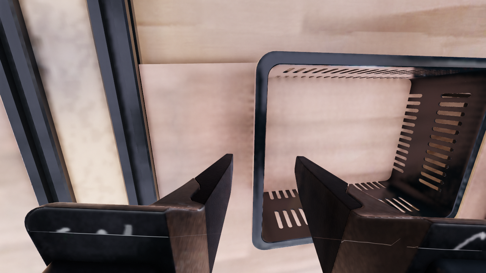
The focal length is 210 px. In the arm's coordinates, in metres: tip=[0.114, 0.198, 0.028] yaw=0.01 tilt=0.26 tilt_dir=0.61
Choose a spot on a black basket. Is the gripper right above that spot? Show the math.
Black basket: at (422, 79)
Where the gripper would land: (259, 158)
Gap right in the image ≈ 0.136 m
Gap up in the image ≈ 0.049 m
Image right, in the arm's axes = (cos(yaw), sin(yaw)) = (cos(0.01), sin(0.01)) = (1.000, 0.010)
Image up, in the arm's axes = (-sin(yaw), cos(yaw)) = (-0.010, 1.000)
Move = gap right * image right + gap up * image up = 0.136 * (1.000, 0.010) + 0.049 * (-0.010, 1.000) = (0.136, 0.050) m
New position = tip + move = (0.114, 0.198) + (0.136, 0.050) = (0.250, 0.248) m
Distance to move = sqrt(0.136^2 + 0.050^2) = 0.145 m
Lined up (within 0.02 m)? 0.145 >= 0.02, so no
